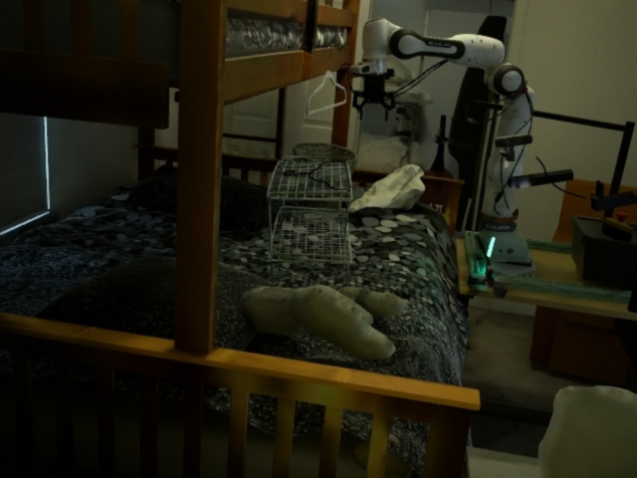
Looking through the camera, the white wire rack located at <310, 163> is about 2.4 m away.
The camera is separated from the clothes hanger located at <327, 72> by 2.7 m.
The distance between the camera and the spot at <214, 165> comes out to 1.3 m.
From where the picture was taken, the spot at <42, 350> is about 1.5 m away.
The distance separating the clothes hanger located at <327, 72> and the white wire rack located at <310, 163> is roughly 0.4 m.
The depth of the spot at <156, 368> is 1.5 m.
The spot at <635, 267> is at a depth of 2.4 m.
